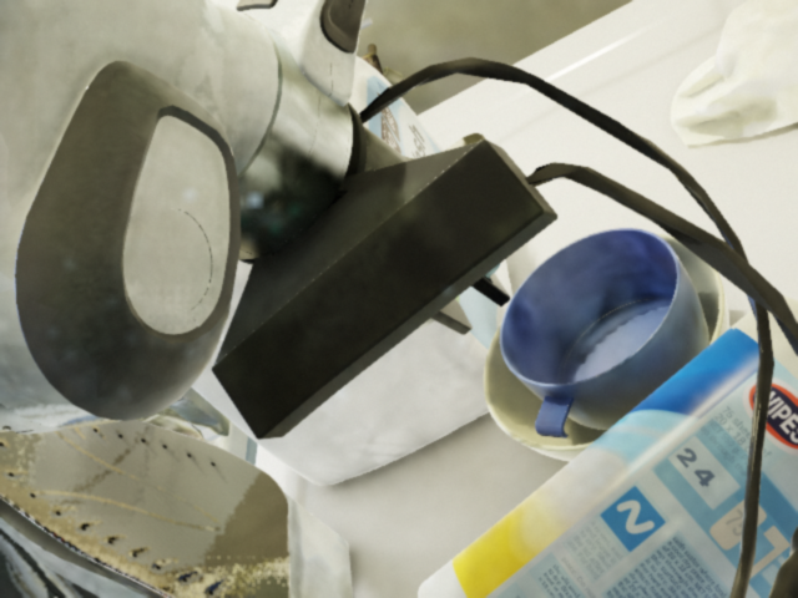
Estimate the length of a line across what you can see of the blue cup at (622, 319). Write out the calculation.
Physical size ~ 10.7 cm
Edge pixels: (514, 373), (693, 284)
Apparent size = sqrt((693 - 514)**2 + (373 - 284)**2) = 200 px
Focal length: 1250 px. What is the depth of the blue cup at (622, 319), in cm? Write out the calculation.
Distance = focal length * physical size / apparent size = 1250 * 10.7 / 200 = 66.9 cm
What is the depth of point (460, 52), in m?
1.288
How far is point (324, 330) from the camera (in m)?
0.471
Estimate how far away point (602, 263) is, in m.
0.704
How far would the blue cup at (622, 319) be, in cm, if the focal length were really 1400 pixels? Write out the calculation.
Distance = focal length * physical size / apparent size = 1400 * 10.7 / 200 = 74.9 cm
